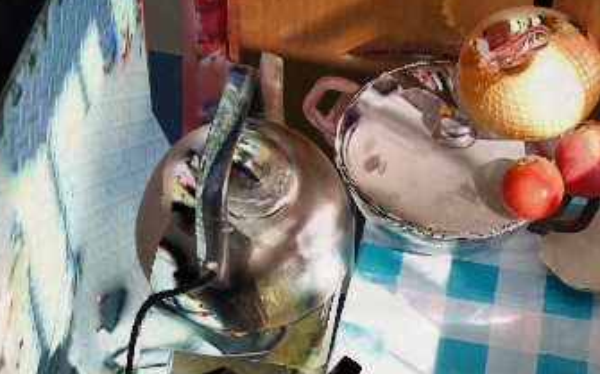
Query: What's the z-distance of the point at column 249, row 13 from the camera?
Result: 1.94 m
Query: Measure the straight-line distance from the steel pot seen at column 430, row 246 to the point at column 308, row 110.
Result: 0.22 m
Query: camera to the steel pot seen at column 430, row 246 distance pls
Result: 1.79 m
